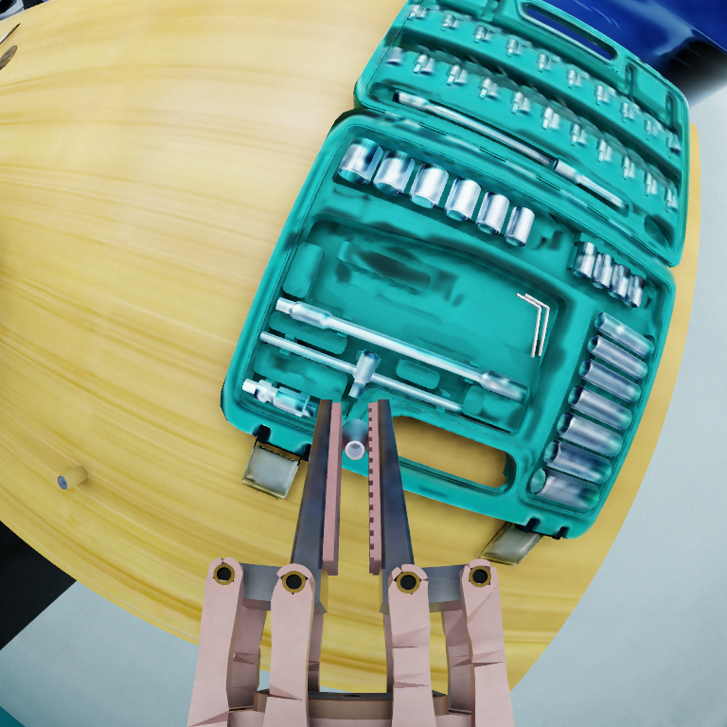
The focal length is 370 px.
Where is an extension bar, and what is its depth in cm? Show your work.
Location: (501, 381)
Edges: (277, 301), (526, 393)
Size in pixels = sqrt((526 - 277)^2 + (393 - 301)^2) = 265 px
Physical size: about 14.2 cm
Distance from the camera = focal length * physical size / size in pixels = 370 * 14.2 / 265 = 19.8 cm
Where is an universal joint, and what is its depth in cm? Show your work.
Location: (294, 401)
Edges: (243, 384), (315, 410)
Size in pixels = sqrt((315 - 243)^2 + (410 - 384)^2) = 77 px
Physical size: about 4.1 cm
Distance from the camera = focal length * physical size / size in pixels = 370 * 4.1 / 77 = 19.7 cm
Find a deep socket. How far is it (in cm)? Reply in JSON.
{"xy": [587, 498], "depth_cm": 19.0}
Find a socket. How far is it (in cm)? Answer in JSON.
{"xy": [523, 227], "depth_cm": 18.4}
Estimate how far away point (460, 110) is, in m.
0.183
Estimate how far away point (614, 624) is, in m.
1.104
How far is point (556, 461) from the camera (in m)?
0.189
